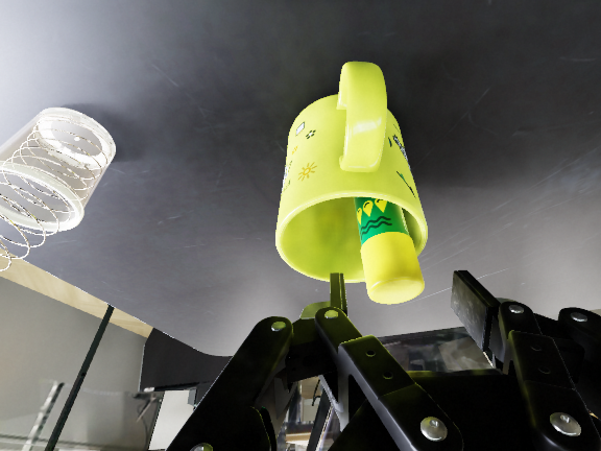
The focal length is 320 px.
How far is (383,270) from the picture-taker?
159mm

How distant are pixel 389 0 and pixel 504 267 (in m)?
0.33

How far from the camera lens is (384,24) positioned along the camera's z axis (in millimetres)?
176

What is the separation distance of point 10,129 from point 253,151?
0.553ft

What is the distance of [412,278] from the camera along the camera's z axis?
0.15m

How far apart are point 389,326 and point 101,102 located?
46.7 cm

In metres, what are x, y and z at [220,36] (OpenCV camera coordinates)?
(-0.045, -0.109, 0.189)

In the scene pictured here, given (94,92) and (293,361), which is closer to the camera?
(293,361)

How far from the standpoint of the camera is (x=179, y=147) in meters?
0.25

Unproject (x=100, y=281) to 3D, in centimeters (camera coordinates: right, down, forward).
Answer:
(-24.1, 6.9, 42.0)

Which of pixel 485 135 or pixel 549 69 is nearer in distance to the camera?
pixel 549 69

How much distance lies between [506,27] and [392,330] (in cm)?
45.9

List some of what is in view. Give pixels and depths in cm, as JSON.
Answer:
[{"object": "yellow green mug", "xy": [338, 134], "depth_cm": 17.8}, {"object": "clear cylindrical container", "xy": [64, 161], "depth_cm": 21.0}]

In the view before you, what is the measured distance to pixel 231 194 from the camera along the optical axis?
0.29 meters

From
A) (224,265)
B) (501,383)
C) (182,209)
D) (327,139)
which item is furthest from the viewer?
(224,265)

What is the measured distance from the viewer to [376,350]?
0.09m

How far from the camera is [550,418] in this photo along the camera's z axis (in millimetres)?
60

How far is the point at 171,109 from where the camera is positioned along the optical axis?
22.9 cm
